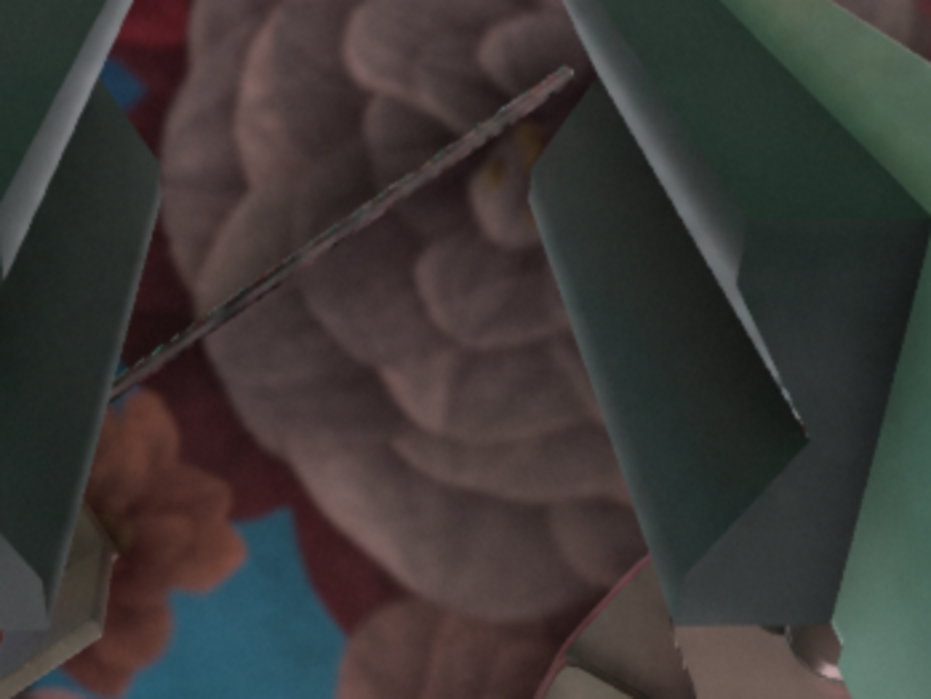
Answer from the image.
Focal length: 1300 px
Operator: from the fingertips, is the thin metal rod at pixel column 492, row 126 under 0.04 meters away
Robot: no
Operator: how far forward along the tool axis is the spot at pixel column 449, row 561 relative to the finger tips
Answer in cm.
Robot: Around 2.6 centimeters to go.
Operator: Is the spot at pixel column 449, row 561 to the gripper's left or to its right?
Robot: Right, judging by the image.
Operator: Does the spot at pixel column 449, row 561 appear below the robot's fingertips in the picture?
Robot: Yes.
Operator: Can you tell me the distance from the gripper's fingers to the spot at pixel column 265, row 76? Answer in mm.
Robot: Looks like 63 millimeters.
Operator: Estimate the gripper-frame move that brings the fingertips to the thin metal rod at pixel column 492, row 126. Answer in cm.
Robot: The gripper should go 1.8 centimeters to the right, 2.3 centimeters down and 4.9 centimeters forward.
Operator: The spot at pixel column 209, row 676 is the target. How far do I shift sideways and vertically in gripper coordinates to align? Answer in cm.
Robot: The in-plane displacement from the gripper axis to the spot at pixel column 209, row 676 amounts to 1.7 centimeters to the left and 8.4 centimeters down.
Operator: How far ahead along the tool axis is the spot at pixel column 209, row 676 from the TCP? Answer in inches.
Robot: Estimated 0.9 inches.
